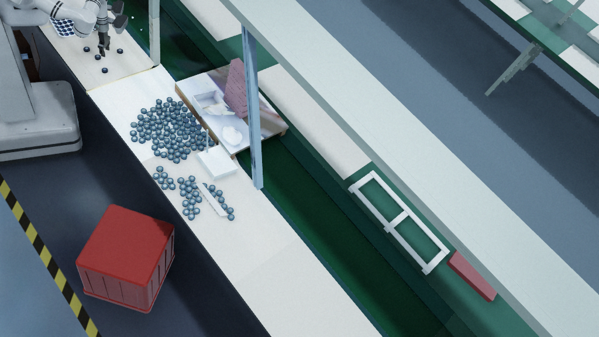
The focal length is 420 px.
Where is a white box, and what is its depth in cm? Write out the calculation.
Position in the image: (213, 158)
Endpoints: (201, 165), (223, 149)
Span in pixels = sqrt((223 - 201)^2 + (165 - 149)^2) = 27 px
Real span: about 12.9 cm
Depth = focal length * real span / span in pixels = 420 * 12.9 / 27 = 200.7 cm
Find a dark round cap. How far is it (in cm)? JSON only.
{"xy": [155, 147], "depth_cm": 192.9}
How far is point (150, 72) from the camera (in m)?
2.173
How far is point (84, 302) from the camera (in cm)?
218.4
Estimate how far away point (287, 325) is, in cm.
167.1
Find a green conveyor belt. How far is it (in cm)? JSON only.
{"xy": [342, 236], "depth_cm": 197.2}
